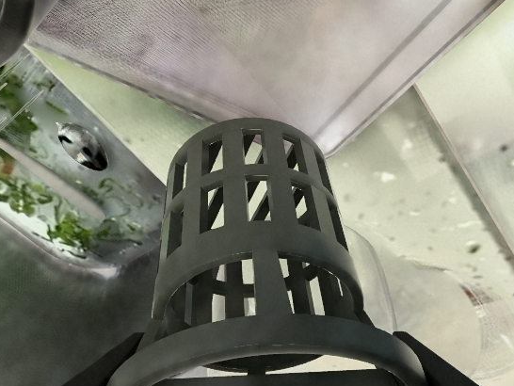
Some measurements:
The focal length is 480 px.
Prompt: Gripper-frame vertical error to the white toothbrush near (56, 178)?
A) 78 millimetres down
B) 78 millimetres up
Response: A

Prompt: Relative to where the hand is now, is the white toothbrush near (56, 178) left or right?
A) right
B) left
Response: B

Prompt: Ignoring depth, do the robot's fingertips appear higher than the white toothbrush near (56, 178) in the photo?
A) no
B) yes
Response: A

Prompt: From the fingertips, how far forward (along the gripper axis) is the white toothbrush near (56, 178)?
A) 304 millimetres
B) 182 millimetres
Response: A

